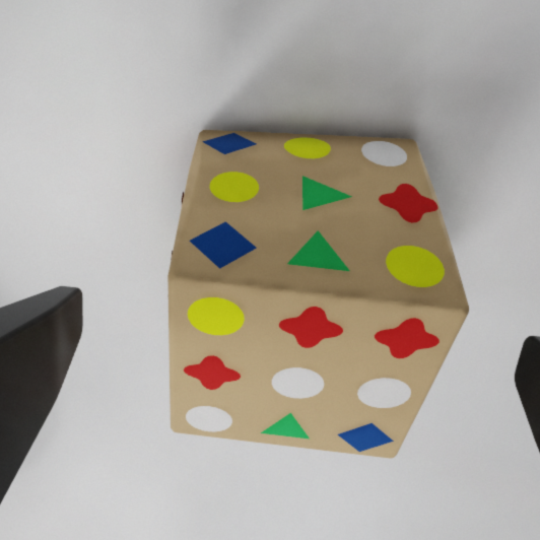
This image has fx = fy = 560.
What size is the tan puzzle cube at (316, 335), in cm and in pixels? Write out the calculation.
Actual size ≈ 7.5 cm
Edges: (311, 448), (325, 135)
Size in the image = √((325 − 311)² + (448 − 135)²) = 313 px
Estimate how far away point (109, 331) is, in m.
0.203
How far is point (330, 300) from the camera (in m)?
0.102
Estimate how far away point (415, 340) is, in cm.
10.7
